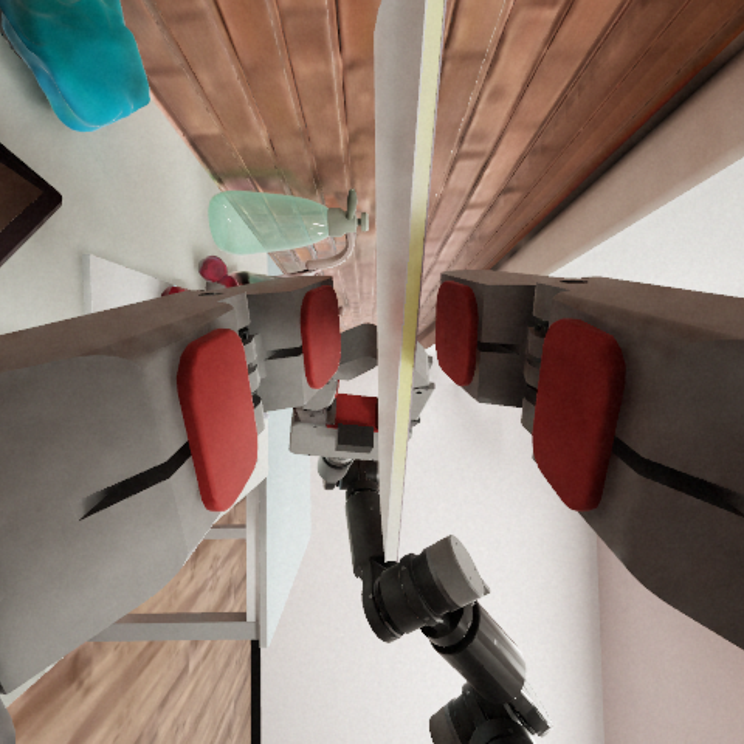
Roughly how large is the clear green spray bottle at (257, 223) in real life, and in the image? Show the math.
Real span ≈ 19.9 cm
Edge pixels: (209, 223), (327, 223)
Span in the image = 327 − 209 = 118 px
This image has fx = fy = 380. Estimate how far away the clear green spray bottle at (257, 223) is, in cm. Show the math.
Distance from the camera = focal length × real span / span in the image = 380 × 19.9 / 118 = 64.1 cm
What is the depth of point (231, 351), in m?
0.068
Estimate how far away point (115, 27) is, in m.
0.328
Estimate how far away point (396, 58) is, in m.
0.111
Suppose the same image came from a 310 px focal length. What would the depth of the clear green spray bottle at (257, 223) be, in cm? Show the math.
Distance from the camera = focal length × real span / span in the image = 310 × 19.9 / 118 = 52.3 cm
